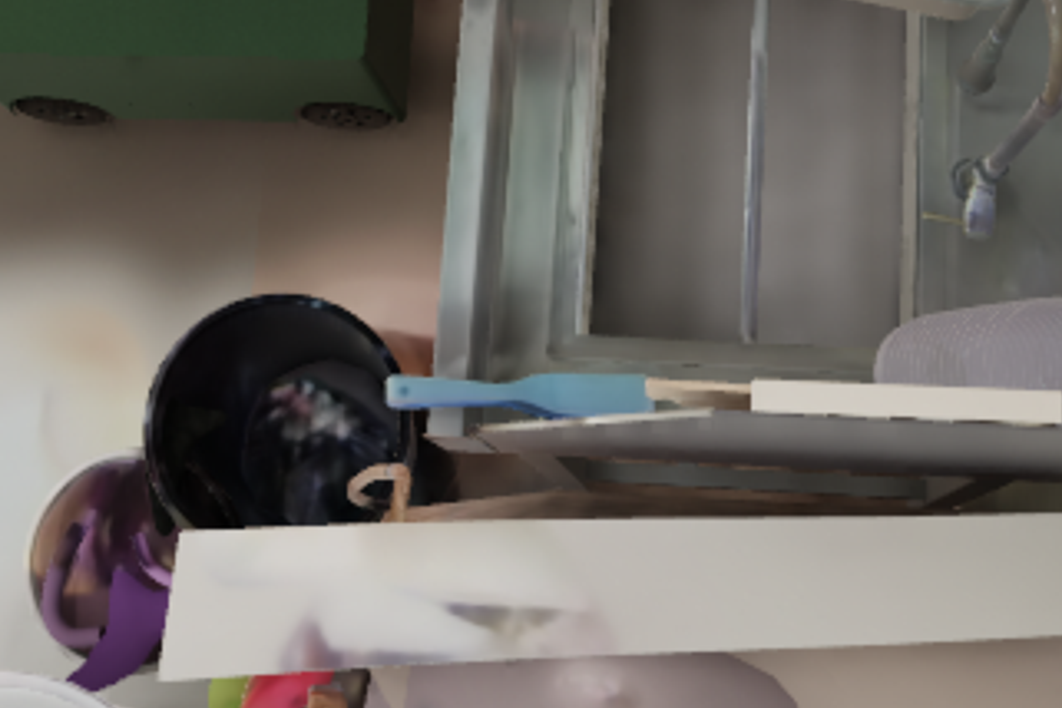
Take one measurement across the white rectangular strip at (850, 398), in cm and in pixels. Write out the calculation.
Real size ≈ 27.0 cm
Edges: (645, 388), (1061, 409)
Size in the image = √((1061 - 645)² + (409 - 388)²) = 417 px
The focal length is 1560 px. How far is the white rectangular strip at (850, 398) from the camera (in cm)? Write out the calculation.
Depth = focal length · real size / size in the image = 1560 · 27.0 / 417 = 101.0 cm
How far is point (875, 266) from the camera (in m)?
1.537
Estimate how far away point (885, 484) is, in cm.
187.1
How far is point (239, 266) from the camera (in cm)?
220.2
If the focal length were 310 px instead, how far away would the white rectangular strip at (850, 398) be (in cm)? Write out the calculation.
Depth = focal length · real size / size in the image = 310 · 27.0 / 417 = 20.1 cm
